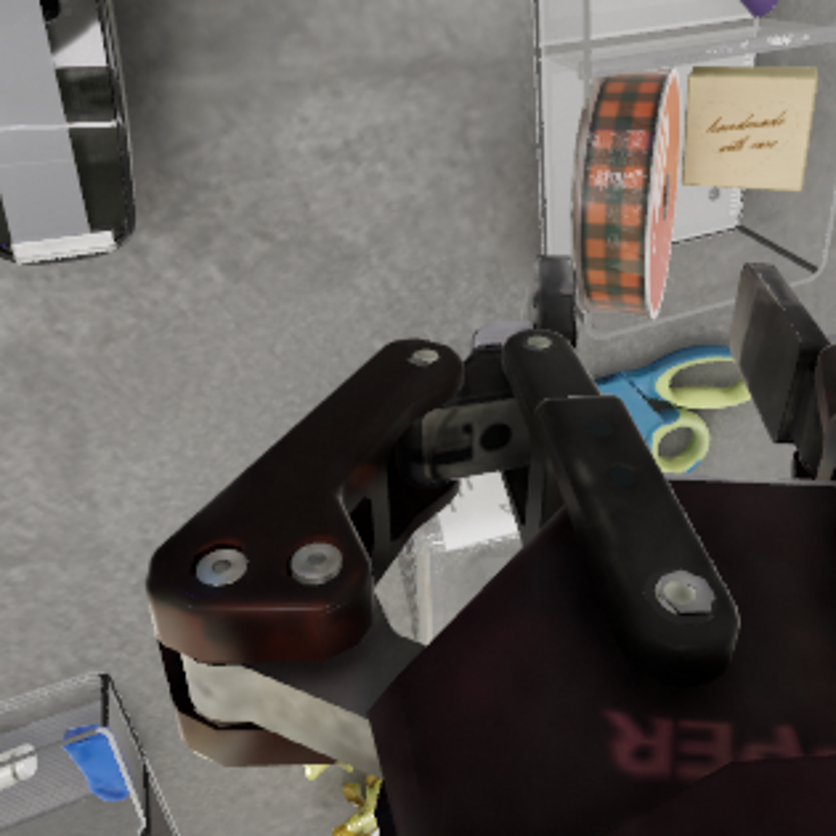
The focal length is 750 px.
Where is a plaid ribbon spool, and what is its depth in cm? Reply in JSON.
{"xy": [606, 213], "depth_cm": 25.8}
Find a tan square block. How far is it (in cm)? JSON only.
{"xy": [773, 128], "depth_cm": 32.4}
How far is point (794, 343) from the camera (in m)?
0.134
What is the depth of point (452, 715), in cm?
6.8
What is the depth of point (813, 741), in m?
0.066
